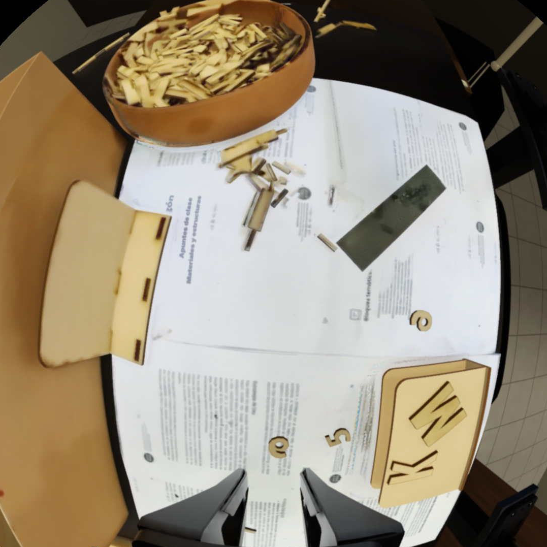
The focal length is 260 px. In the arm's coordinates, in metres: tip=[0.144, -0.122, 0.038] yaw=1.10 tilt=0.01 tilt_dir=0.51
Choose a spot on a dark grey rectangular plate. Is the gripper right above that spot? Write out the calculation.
Dark grey rectangular plate: at (371, 242)
Where the gripper would land: (276, 451)
Gap right in the picture: about 0.059 m
Gap up in the picture: about 0.135 m
Picture right, in the arm's axes = (cos(yaw), sin(yaw)) = (cos(1.10), sin(1.10)) = (0.454, 0.891)
Picture up, in the arm's axes = (-sin(yaw), cos(yaw)) = (-0.891, 0.454)
Move = gap right * picture right + gap up * picture up = 0.059 * (0.454, 0.891) + 0.135 * (-0.891, 0.454) = (-0.093, 0.114) m
Target = tip + move = (0.144, -0.122) + (-0.093, 0.114) = (0.051, -0.008) m
Length of the move = sqrt((-0.093)^2 + 0.114^2) = 0.147 m
Lined up (within 0.02 m)? 0.147 >= 0.02, so no
